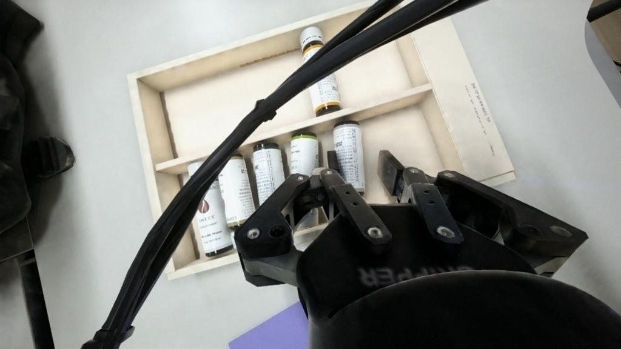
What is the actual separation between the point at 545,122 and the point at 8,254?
0.519 m

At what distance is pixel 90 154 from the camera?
7.61 inches

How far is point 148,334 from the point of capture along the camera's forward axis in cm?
17.4

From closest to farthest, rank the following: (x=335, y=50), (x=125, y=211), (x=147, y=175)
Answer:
(x=335, y=50) < (x=147, y=175) < (x=125, y=211)

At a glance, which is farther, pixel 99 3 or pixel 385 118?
pixel 99 3

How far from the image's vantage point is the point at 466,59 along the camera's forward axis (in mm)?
162

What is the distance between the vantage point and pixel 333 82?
0.168 metres

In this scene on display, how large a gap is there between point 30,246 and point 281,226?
0.277 meters

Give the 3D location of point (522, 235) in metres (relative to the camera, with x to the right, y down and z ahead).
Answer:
(0.082, 0.024, 0.076)

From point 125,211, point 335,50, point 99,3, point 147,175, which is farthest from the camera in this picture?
point 99,3

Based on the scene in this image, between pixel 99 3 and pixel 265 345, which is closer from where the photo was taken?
pixel 265 345

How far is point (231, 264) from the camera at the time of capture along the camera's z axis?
177 millimetres

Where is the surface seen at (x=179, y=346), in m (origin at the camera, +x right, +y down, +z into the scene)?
(-0.115, 0.151, 0.172)

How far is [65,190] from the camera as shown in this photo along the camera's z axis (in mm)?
190

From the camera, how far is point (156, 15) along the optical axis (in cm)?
20.7

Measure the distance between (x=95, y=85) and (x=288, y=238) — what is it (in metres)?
0.271

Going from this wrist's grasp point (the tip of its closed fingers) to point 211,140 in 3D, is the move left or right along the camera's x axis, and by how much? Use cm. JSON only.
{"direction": "left", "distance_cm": 13.4}

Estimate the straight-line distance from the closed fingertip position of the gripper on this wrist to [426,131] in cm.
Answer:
7.5

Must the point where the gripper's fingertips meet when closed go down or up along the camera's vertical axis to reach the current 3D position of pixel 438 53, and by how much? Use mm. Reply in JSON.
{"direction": "up", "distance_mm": 89}

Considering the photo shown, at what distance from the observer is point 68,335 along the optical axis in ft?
0.577

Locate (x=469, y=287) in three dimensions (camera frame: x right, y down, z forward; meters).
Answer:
(0.028, 0.020, 0.035)

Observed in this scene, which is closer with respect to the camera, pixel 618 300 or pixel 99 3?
pixel 618 300

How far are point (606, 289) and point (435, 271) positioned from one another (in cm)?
23.7

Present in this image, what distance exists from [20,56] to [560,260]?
45.4 centimetres

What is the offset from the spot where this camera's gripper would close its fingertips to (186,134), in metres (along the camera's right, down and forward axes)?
(-0.159, -0.026, 0.021)

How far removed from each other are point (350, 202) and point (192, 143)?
0.171 metres

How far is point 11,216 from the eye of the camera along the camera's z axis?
167mm
